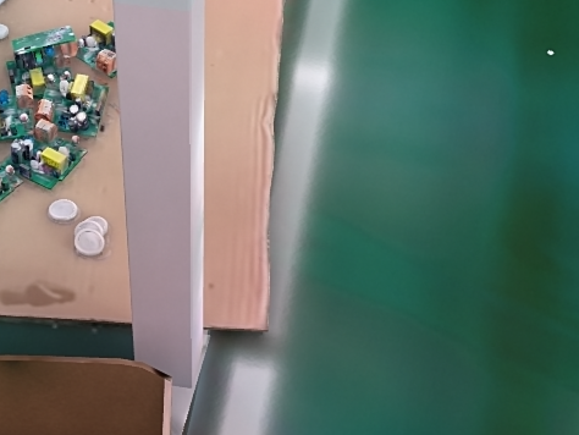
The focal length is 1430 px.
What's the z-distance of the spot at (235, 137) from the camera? about 106.7 centimetres
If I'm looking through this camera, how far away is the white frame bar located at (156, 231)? about 80.4 centimetres
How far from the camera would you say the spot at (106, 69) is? about 109.8 centimetres
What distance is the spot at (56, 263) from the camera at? about 98.0 centimetres
